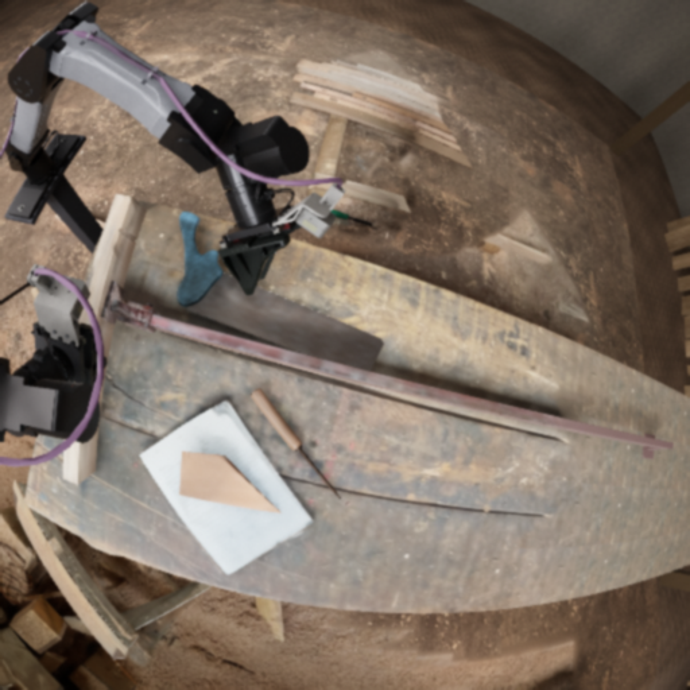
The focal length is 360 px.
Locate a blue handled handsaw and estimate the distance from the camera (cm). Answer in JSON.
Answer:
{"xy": [229, 301], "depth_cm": 54.9}

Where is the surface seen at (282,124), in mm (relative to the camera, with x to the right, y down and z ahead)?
(-70, -245, 343)

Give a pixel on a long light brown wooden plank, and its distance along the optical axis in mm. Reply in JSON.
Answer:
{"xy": [130, 213], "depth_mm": 409}

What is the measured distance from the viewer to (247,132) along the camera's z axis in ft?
1.16

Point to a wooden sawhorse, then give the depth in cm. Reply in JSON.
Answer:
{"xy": [88, 617], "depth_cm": 51.1}

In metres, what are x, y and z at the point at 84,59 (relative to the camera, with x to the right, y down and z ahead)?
(-0.276, -0.301, 0.219)

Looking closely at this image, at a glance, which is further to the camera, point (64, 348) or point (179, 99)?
point (64, 348)

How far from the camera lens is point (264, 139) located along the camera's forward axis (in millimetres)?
338

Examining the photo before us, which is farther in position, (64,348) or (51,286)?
(64,348)

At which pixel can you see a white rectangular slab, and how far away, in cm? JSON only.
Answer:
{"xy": [210, 526], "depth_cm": 47.1}

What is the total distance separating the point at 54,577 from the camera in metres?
0.56

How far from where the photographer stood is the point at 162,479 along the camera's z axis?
46.8 cm

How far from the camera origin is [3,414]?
0.722 feet

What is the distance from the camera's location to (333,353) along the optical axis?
57.4 centimetres

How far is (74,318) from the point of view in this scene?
1.013ft

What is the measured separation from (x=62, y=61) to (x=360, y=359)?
595mm

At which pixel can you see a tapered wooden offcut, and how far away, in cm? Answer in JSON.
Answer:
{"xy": [206, 485], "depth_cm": 46.0}

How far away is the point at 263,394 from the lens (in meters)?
0.53

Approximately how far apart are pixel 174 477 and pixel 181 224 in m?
0.41

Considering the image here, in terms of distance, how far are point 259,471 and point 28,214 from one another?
65.7 cm

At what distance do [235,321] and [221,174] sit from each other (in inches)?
9.08
